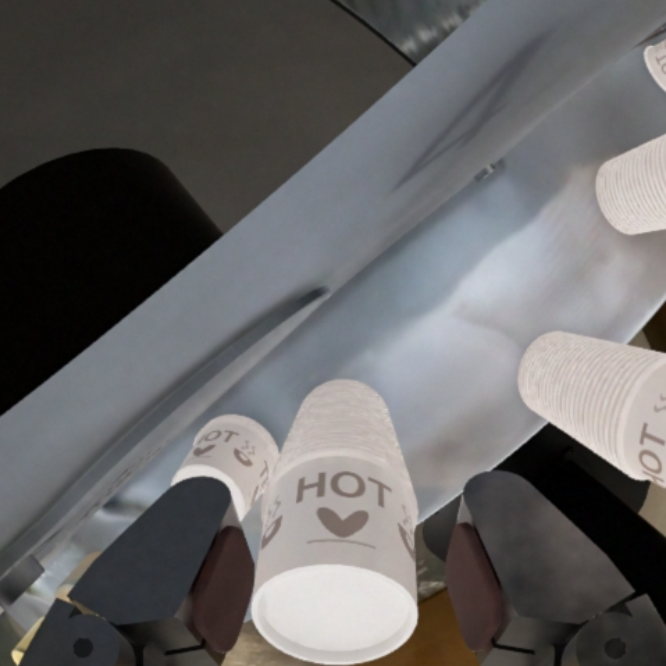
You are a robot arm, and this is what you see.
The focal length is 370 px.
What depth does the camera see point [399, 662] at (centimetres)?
It's about 96.6 centimetres away.

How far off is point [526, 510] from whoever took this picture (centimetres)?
7.7 centimetres, roughly.

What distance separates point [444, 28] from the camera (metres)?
Close to 0.122 metres.

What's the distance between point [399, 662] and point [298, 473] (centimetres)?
I get 146.6 centimetres.

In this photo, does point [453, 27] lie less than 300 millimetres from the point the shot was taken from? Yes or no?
yes

